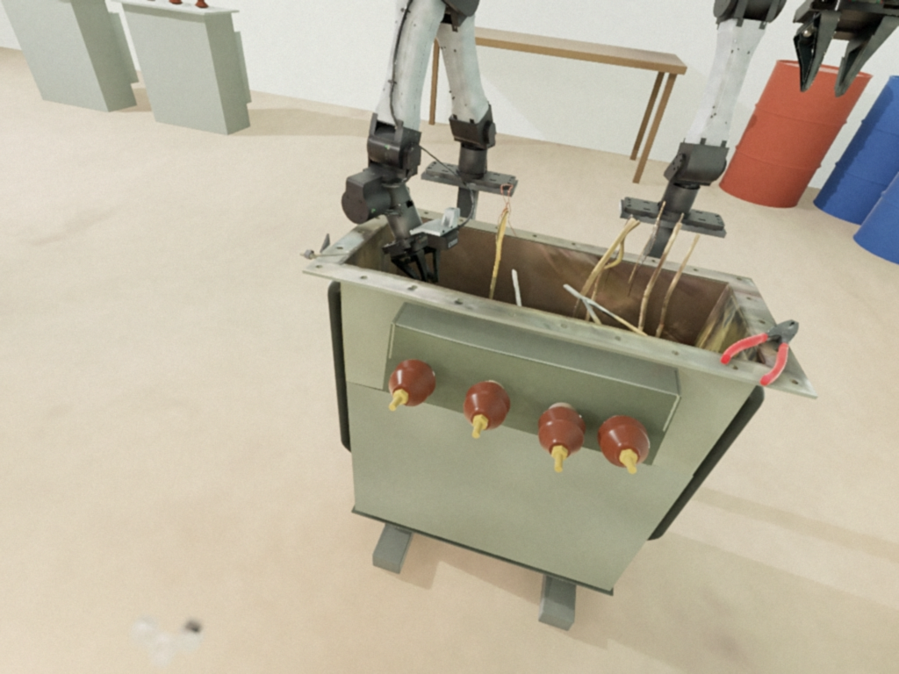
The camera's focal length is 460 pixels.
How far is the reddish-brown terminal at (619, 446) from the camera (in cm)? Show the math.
True span ~ 7.1 cm
Endpoints: (609, 462), (637, 420)
Span in the image = sqrt((637 - 609)**2 + (462 - 420)**2) = 50 px
Depth = focal length * true span / span in the image = 460 * 7.1 / 50 = 65.3 cm
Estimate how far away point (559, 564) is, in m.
1.089
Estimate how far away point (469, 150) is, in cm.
97.5
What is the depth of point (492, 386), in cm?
67.0
